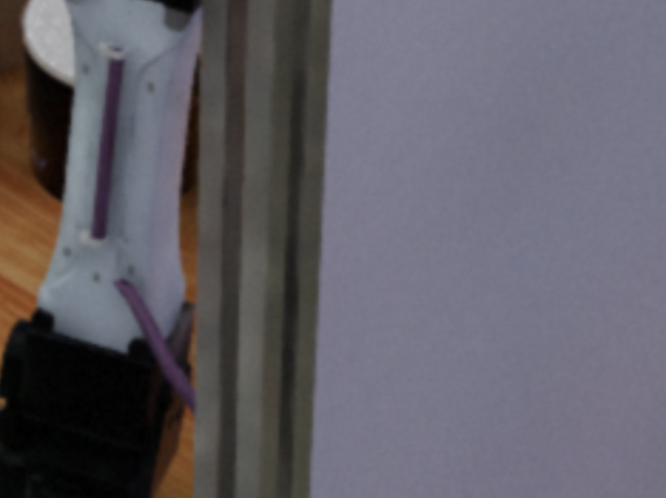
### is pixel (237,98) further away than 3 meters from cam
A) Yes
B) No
B

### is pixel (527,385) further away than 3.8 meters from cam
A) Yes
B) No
B

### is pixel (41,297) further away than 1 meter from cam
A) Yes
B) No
A

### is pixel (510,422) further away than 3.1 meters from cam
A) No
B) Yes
A

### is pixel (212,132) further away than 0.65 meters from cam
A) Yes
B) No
A

